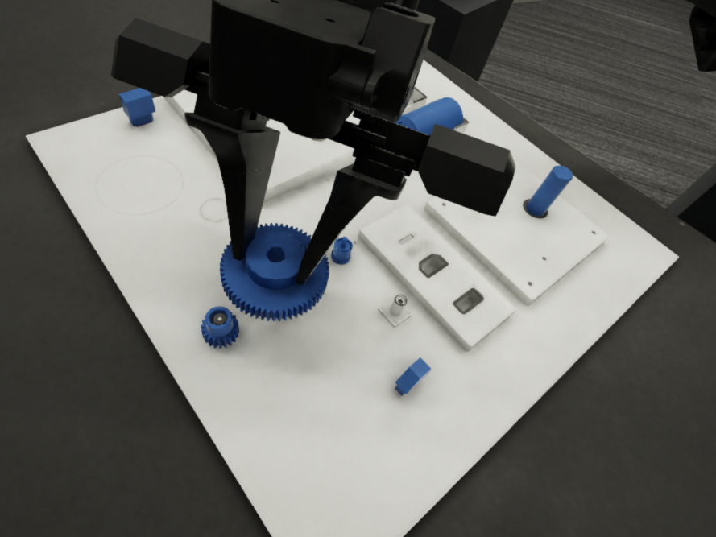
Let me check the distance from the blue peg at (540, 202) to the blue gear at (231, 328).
about 25.9 cm
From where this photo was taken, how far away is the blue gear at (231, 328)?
about 27.0 cm
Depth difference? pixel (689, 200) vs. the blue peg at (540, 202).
about 20.7 cm
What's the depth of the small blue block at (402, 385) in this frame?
about 26.7 cm
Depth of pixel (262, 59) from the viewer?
about 13.8 cm
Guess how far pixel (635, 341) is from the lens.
about 34.1 cm
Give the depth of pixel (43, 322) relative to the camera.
about 27.0 cm
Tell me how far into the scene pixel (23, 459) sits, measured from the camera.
about 22.8 cm
